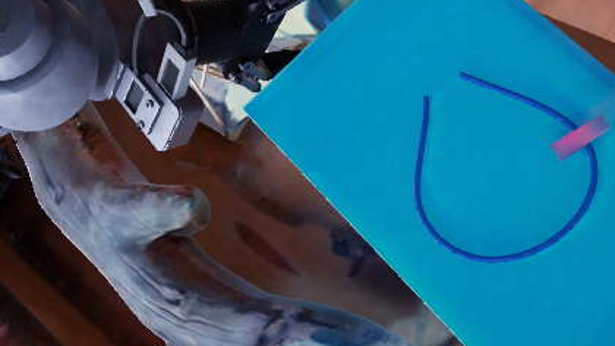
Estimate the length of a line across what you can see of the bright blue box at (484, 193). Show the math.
Physical span ≈ 21.5 cm
Edges: (398, 275), (612, 73)
Span in the image = √((612 - 398)² + (275 - 73)²) = 294 px
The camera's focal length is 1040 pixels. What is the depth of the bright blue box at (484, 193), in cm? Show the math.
Distance from the camera = focal length × physical span / span in the image = 1040 × 21.5 / 294 = 76.1 cm
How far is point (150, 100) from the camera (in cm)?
69.0
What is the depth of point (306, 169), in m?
0.826
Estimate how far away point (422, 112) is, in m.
0.803
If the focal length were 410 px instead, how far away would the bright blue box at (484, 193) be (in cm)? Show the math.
Distance from the camera = focal length × physical span / span in the image = 410 × 21.5 / 294 = 30.0 cm
